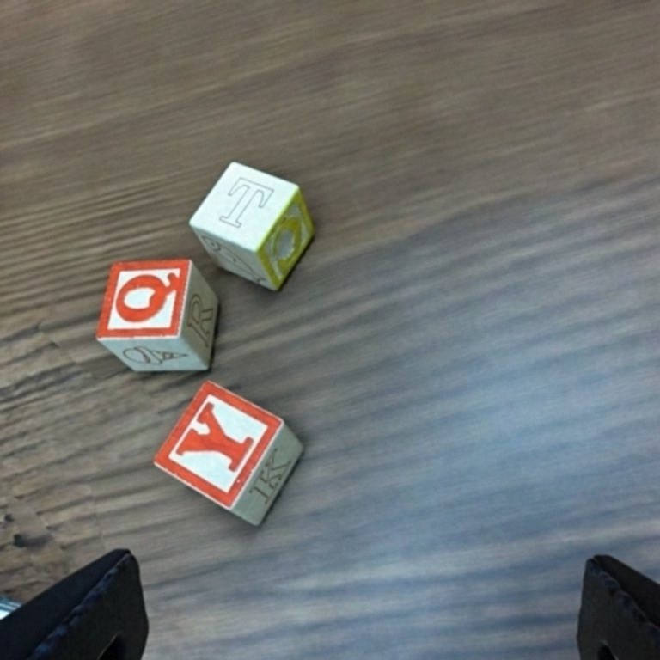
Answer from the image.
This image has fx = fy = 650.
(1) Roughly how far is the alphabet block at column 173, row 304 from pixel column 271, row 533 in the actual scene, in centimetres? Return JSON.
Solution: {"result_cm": 8.2}
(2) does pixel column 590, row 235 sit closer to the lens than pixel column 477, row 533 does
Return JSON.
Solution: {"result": false}
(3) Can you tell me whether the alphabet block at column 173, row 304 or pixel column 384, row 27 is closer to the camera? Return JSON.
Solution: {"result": "alphabet block at column 173, row 304"}
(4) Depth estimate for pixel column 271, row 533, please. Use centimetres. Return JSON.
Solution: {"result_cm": 21.0}
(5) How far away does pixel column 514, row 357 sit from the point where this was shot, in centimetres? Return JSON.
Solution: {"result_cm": 22.0}
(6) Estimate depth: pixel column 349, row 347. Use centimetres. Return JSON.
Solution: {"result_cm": 23.3}
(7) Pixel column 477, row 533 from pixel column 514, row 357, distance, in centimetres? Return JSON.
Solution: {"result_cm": 6.0}
